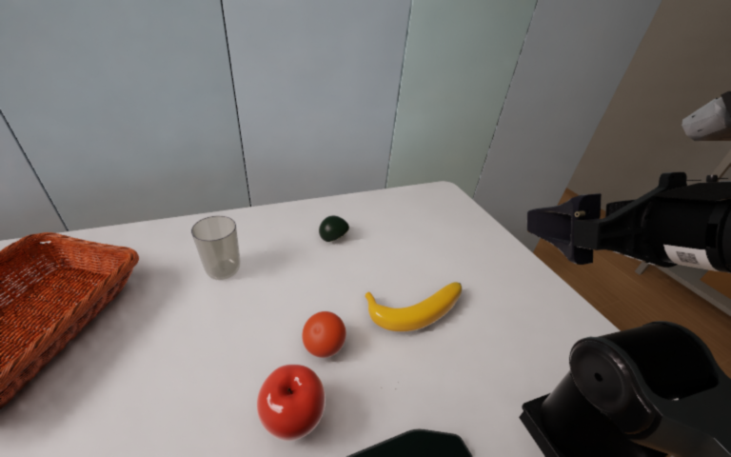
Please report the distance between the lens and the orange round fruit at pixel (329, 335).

Approximately 47.1 centimetres.

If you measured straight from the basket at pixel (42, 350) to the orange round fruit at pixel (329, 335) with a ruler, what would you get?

Approximately 34.5 centimetres.

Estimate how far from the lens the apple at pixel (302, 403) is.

Approximately 37.1 centimetres.

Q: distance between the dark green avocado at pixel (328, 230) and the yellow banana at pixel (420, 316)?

Approximately 25.9 centimetres.

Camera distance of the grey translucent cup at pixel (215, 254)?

Approximately 55.2 centimetres.

